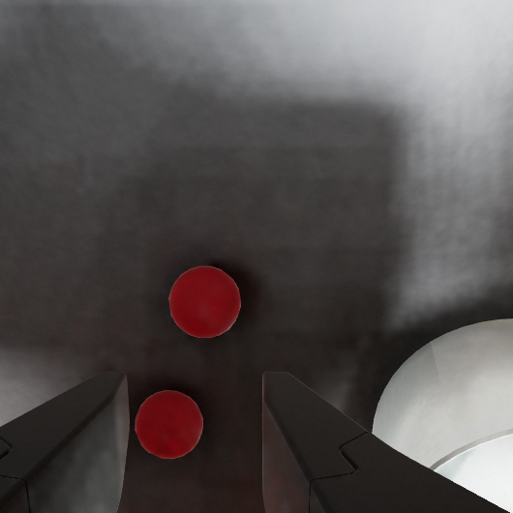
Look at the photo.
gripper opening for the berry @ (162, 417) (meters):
0.013
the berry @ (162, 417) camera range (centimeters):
21.3
